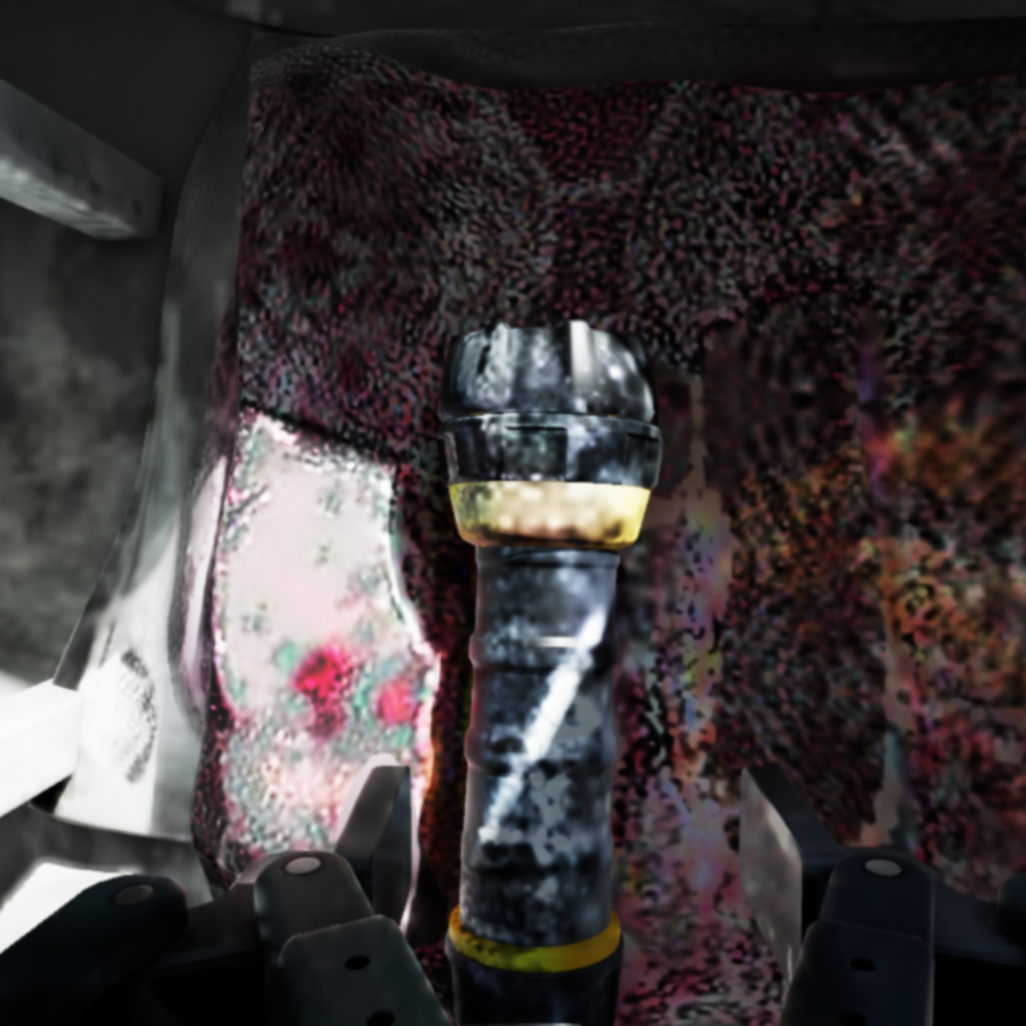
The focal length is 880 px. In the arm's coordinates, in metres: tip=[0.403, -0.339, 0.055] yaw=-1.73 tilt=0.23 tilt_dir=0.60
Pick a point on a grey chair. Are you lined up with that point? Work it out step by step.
Grey chair: at (20, 158)
Going straight down, the gripper lands at: (618, 719)
Offset right in the picture ≈ -0.211 m
Offset up in the picture ≈ 0.193 m
Picture right, in the arm's axes = (cos(yaw), sin(yaw)) = (cos(-1.73), sin(-1.73)) = (-0.159, -0.987)
Picture up, in the arm's axes = (-sin(yaw), cos(yaw)) = (0.987, -0.159)
Move = offset right × picture right + offset up × picture up = -0.211 × (-0.159, -0.987) + 0.193 × (0.987, -0.159) = (0.224, 0.178) m
Goal = tip + move = (0.403, -0.339) + (0.224, 0.178) = (0.627, -0.161) m
Length of the move = √(0.224² + 0.178²) = 0.286 m
Lined up (within 0.02 m)? 0.286 ≥ 0.02, so no
